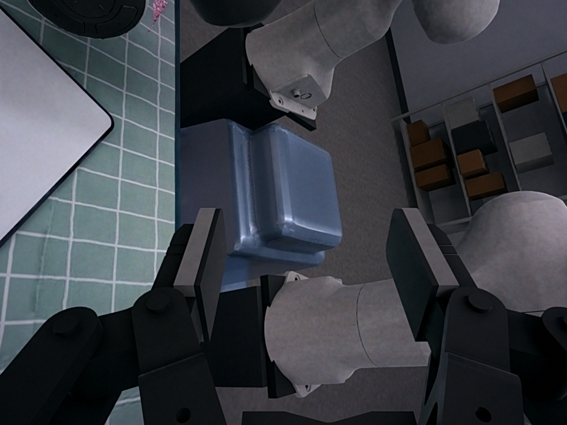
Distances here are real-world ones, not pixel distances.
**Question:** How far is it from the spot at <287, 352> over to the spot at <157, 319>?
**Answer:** approximately 48 centimetres

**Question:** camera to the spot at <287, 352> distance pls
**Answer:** approximately 53 centimetres

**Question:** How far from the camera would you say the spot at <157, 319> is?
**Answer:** approximately 8 centimetres

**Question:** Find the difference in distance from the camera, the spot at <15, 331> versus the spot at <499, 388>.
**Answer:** approximately 25 centimetres

